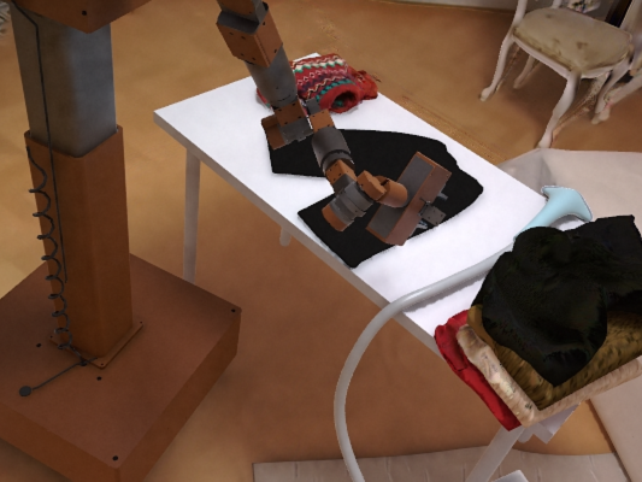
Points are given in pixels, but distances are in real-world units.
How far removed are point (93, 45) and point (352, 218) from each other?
0.557 meters

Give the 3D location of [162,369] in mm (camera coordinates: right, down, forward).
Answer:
(-406, 327, 1705)

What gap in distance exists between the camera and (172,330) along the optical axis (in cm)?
179.6

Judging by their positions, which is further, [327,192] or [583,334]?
[327,192]

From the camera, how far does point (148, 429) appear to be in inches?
62.23

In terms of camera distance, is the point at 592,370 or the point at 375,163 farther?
the point at 375,163

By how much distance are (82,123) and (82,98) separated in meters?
0.051

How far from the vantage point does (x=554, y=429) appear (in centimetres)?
121.1

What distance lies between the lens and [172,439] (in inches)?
70.33

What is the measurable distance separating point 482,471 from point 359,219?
24.48 inches

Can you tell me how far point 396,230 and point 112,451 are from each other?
87.2cm

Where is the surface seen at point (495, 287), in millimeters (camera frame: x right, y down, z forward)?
(315, 84, 1212)

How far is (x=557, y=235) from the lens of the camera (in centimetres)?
127.1

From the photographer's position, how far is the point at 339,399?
141.5 cm

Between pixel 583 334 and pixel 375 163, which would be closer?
pixel 583 334

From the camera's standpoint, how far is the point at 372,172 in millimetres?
1658

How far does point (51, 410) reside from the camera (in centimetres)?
157.6

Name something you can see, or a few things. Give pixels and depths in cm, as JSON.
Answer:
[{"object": "long hose", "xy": [401, 303], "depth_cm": 133.7}, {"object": "black garment", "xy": [572, 297], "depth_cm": 118.9}]
